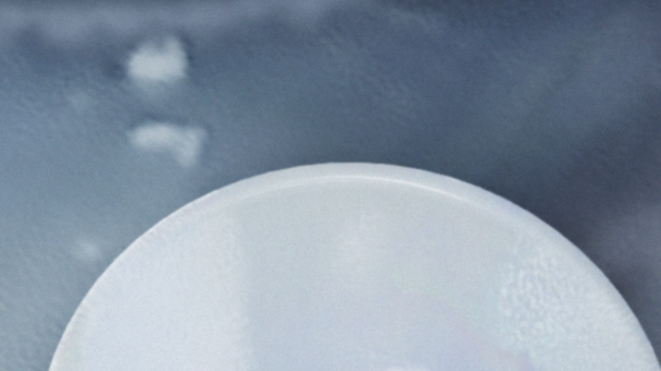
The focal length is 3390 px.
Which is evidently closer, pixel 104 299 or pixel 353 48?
pixel 104 299

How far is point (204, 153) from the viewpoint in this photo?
2.015 ft

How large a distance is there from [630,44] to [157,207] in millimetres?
93

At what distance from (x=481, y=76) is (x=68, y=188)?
0.079 meters

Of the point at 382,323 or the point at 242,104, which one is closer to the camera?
the point at 382,323

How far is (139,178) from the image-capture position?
24.07 inches

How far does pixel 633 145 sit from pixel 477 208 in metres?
0.075

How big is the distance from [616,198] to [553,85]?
0.025 m

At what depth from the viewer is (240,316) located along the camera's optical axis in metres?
0.570

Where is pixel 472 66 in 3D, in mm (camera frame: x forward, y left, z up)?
(624, -26, 22)

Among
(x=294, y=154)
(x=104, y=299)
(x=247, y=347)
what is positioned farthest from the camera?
(x=294, y=154)

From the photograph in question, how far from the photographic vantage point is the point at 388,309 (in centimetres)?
57.5

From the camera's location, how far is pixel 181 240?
54.7 cm

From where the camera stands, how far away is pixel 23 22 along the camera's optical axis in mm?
625

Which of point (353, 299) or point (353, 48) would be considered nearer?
point (353, 299)

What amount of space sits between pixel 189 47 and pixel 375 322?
75mm

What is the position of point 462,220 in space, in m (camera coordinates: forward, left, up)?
(0.553, -0.022, -0.006)

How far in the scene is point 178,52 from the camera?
24.52 inches

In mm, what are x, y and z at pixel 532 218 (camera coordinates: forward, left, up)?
(549, -33, -5)

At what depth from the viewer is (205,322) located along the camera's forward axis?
0.566 metres

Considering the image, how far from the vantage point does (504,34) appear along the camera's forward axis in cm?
62.7

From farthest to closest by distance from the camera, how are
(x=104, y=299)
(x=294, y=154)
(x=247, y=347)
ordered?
(x=294, y=154), (x=247, y=347), (x=104, y=299)

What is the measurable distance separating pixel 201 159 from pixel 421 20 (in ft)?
0.164
